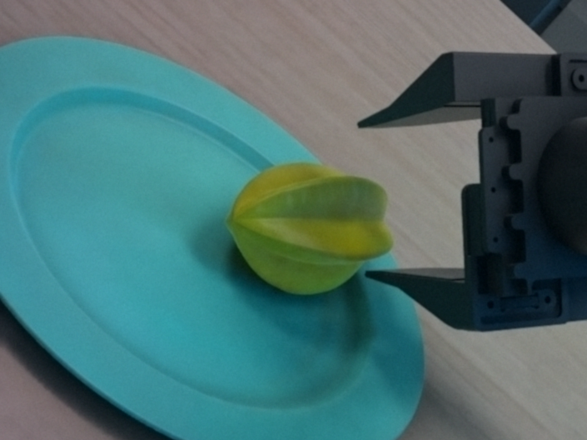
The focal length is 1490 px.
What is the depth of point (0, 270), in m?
0.57
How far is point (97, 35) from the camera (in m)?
0.74
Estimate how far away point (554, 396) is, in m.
0.80
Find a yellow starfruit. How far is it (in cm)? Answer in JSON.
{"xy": [296, 212], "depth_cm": 66.1}
